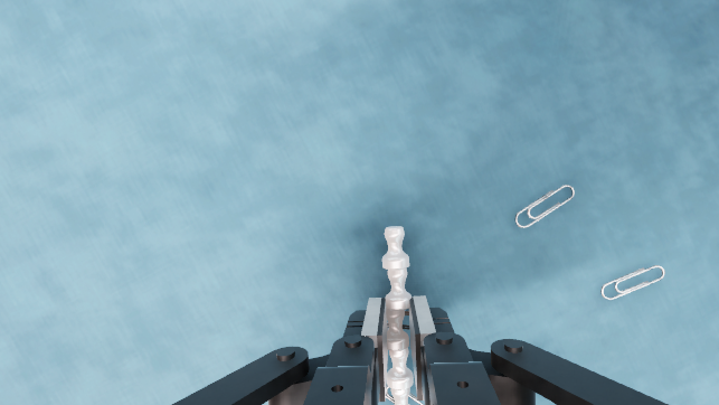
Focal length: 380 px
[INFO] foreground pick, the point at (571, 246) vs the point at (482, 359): The point at (482, 359).
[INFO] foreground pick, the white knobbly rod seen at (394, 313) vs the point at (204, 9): The white knobbly rod seen at (394, 313).
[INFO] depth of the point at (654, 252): 15.7 centimetres.
